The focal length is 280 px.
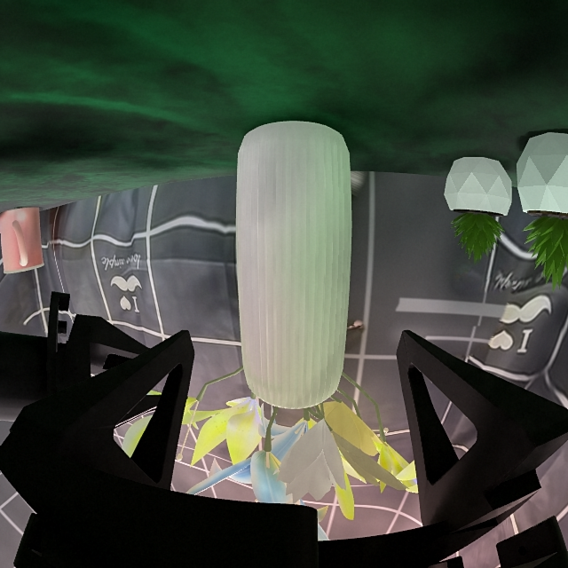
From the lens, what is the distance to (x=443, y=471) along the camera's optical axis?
0.074m

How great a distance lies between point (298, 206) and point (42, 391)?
177mm

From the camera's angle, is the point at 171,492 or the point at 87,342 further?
the point at 87,342

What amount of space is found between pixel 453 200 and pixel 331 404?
20.1 centimetres

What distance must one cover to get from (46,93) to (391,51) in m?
0.126

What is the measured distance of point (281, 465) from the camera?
0.501 ft

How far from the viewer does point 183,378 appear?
10.4 cm

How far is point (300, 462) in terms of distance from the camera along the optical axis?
0.484ft

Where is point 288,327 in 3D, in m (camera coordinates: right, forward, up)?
(0.003, 0.159, -0.025)

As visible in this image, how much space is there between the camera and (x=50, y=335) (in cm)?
12.2

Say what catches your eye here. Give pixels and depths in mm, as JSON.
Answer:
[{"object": "pale plant foliage", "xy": [312, 469], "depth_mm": 148}, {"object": "pale olive foliage", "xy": [369, 469], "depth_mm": 151}, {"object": "yellow lily", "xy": [232, 427], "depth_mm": 245}, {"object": "potted succulent", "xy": [489, 182], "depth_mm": 159}, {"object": "white ribbed vase", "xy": [295, 180], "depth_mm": 140}]

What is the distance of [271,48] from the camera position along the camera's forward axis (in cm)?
6.7

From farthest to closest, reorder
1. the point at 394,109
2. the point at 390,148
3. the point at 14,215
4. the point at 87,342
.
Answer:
the point at 14,215 > the point at 390,148 > the point at 87,342 > the point at 394,109

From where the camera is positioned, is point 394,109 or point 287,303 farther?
point 287,303

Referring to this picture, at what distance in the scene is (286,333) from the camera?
15.9 cm

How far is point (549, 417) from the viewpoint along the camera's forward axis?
0.038 meters

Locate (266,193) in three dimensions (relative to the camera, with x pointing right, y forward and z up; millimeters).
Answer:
(-9, 145, 48)

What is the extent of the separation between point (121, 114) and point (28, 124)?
5.1cm
